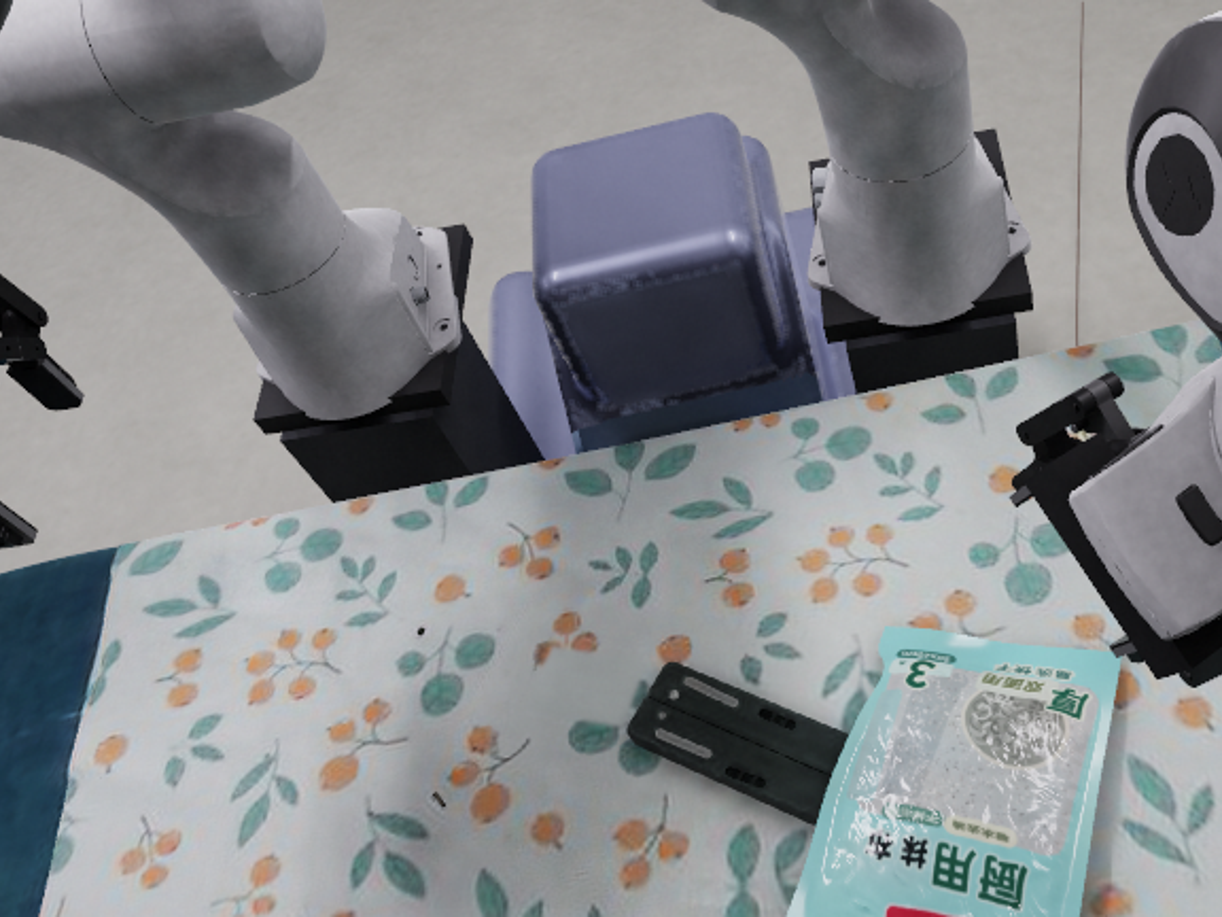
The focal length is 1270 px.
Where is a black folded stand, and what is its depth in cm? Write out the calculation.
Pixel: (724, 727)
Opposite edges: (718, 783), (757, 696)
Size in pixels = √((757 − 718)² + (783 − 696)²) = 95 px
Real size ≈ 6.3 cm
Distance from the camera = focal length × real size / size in pixels = 1270 × 6.3 / 95 = 84.2 cm
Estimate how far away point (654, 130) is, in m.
1.209
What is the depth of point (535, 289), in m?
1.132
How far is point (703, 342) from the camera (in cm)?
118.5
